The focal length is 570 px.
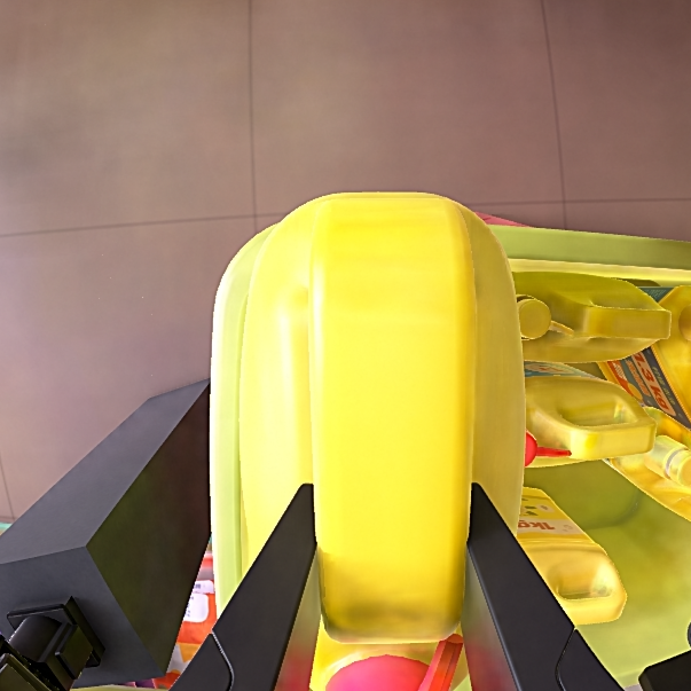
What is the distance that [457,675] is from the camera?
0.137m

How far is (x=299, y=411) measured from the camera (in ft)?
0.402

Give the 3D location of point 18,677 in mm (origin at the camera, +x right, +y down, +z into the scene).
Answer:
(-210, 221, 284)

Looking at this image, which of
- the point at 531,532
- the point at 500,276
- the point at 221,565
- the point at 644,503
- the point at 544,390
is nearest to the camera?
the point at 500,276

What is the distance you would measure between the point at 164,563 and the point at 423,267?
1.790 ft

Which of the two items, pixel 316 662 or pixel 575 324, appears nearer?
pixel 316 662

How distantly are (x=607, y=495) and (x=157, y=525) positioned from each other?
20.81 inches

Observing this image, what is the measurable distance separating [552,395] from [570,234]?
0.152 meters

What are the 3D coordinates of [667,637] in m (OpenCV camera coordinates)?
(0.288, 0.283, 0.422)

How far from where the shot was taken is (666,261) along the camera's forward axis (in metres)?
0.330

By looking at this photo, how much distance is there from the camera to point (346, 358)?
7.7 cm

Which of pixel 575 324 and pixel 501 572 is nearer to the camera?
pixel 501 572

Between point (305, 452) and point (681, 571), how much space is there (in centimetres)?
58.9

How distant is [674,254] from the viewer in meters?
0.330

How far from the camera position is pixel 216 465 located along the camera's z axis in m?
0.333

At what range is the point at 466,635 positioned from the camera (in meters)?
0.087

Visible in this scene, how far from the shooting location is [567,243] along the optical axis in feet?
1.063

